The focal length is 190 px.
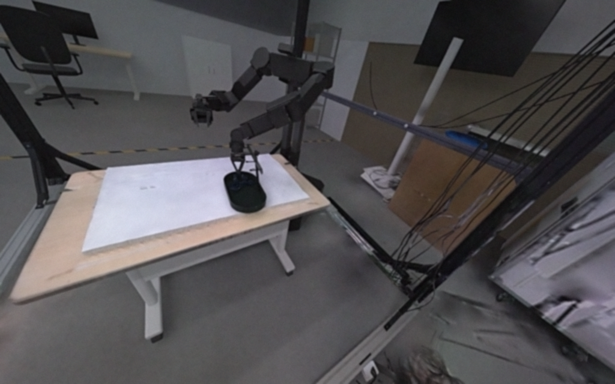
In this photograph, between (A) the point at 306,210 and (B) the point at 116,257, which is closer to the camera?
(B) the point at 116,257

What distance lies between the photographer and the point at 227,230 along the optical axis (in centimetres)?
70.8

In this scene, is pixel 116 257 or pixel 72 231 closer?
pixel 116 257

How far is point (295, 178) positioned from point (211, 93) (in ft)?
2.458

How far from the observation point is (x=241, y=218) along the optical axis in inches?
30.22

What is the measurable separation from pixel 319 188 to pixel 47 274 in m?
1.524

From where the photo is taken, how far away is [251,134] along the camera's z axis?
884mm

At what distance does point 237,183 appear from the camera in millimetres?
888

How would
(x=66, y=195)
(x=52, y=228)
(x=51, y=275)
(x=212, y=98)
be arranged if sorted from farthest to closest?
(x=212, y=98)
(x=66, y=195)
(x=52, y=228)
(x=51, y=275)

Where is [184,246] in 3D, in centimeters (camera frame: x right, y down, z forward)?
(-41.3, 18.4, 62.0)

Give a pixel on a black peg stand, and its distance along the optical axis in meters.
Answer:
(257, 197), 0.855 meters

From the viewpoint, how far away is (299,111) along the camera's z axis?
833 mm

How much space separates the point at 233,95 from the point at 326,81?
659mm

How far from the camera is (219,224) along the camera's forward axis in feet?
2.367

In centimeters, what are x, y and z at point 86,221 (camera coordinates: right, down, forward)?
(-75.3, 9.9, 63.0)

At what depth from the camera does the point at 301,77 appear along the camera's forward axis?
42.09 inches

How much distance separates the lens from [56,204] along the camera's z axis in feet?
2.165

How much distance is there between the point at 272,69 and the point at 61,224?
115.2cm
